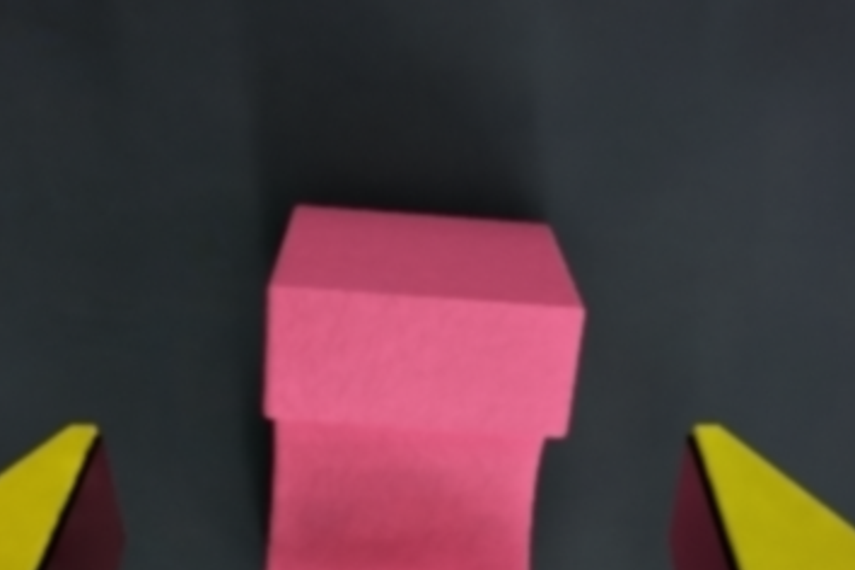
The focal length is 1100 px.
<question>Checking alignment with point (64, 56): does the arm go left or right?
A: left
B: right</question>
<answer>A</answer>
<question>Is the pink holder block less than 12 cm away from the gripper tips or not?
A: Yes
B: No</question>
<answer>A</answer>
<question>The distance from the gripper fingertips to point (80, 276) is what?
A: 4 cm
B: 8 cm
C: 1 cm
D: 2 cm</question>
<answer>B</answer>
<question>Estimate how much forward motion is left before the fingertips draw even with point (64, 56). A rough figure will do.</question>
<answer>7 cm</answer>
